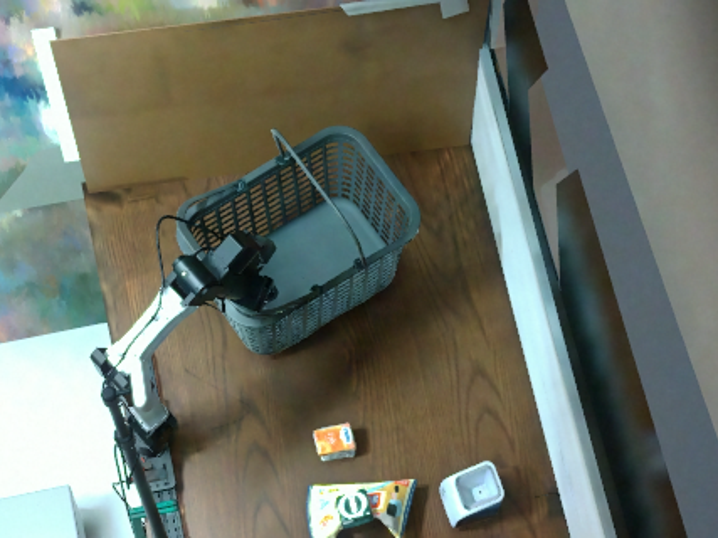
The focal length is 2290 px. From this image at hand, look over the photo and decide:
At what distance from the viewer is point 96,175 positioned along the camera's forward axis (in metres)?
4.73

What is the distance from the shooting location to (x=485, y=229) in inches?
187.14

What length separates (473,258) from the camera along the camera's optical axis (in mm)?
4725

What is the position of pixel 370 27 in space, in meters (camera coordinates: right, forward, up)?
(0.022, 4.362, 0.460)

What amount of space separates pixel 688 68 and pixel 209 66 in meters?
1.67

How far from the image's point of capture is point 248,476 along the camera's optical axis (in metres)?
4.52

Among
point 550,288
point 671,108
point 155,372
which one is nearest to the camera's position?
point 671,108

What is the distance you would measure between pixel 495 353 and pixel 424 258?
0.26 metres

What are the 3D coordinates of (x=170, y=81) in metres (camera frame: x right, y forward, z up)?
(-0.365, 4.435, 0.364)

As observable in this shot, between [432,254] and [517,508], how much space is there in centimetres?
57.6

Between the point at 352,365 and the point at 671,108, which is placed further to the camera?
the point at 352,365

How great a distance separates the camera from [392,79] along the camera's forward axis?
4.55 metres

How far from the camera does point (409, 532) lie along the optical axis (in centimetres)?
446.9

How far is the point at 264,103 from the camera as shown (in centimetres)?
456.5

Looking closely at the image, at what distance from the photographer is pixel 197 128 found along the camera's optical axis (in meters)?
4.62

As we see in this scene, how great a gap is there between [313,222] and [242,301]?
0.57 meters
